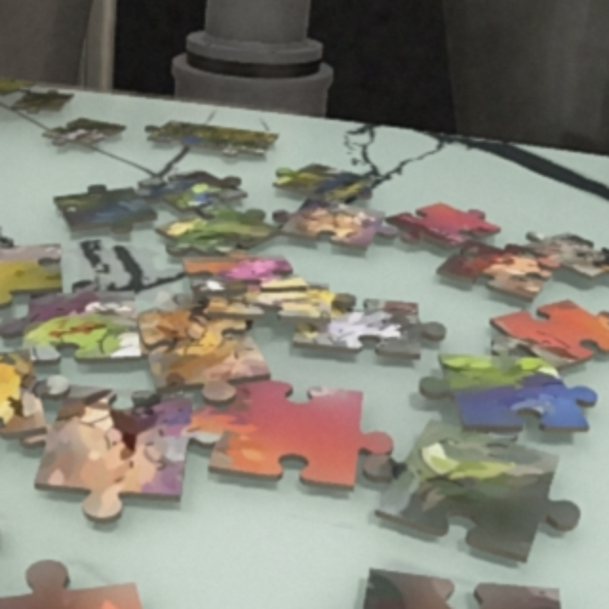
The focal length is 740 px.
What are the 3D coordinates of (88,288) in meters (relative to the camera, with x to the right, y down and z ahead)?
(-0.061, -0.003, 0.202)

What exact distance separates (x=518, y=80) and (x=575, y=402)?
1105 mm

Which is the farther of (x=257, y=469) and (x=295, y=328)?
(x=295, y=328)

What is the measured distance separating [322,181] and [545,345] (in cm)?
13.2

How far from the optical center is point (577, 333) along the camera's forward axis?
0.196 metres

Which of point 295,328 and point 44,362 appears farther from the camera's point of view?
point 295,328

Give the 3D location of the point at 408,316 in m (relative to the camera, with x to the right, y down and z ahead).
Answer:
(0.028, 0.003, 0.201)

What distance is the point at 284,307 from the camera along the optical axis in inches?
7.59

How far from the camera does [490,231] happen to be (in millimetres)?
259

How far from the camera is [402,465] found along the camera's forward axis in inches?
5.79

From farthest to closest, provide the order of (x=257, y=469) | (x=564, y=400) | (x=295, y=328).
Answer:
(x=295, y=328)
(x=564, y=400)
(x=257, y=469)

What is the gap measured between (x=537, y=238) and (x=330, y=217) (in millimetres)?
75

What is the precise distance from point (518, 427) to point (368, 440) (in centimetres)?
3.3

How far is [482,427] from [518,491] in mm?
20

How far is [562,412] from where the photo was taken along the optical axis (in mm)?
162

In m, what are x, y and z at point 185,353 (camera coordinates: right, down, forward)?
(-0.028, 0.012, 0.175)

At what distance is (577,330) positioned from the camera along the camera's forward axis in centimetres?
19.8

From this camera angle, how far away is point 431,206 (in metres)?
0.277

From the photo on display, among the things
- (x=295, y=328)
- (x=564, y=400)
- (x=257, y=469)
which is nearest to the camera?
(x=257, y=469)

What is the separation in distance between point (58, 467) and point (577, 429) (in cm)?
11.1

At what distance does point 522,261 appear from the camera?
237mm

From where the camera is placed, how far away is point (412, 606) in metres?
0.115
